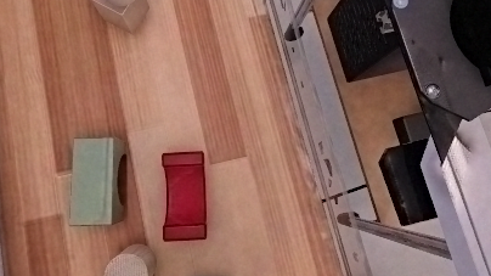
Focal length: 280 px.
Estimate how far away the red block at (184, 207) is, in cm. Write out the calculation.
Physical size ~ 5.9 cm
Opposite edges: (184, 152), (185, 240)
Size in pixels = sqrt((185 - 184)**2 + (240 - 152)**2) = 88 px
Depth = focal length * physical size / size in pixels = 280 * 5.9 / 88 = 18.8 cm
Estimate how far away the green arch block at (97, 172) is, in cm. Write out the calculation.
Physical size ~ 5.9 cm
Opposite edges: (96, 225), (99, 137)
Size in pixels = sqrt((99 - 96)**2 + (225 - 137)**2) = 88 px
Depth = focal length * physical size / size in pixels = 280 * 5.9 / 88 = 18.8 cm
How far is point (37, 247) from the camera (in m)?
0.211
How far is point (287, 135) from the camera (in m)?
0.227
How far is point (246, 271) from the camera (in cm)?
21.0
